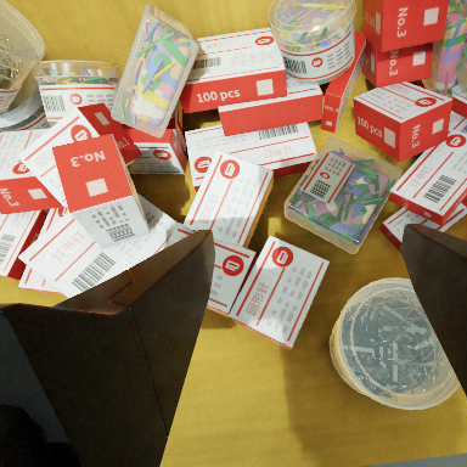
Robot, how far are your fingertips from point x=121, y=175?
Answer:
About 0.106 meters
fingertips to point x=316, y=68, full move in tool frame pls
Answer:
Right by 0.016 meters, up by 0.048 meters, forward by 0.149 meters
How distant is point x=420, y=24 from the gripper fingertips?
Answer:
About 0.177 meters
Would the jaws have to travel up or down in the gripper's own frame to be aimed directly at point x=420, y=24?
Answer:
Up
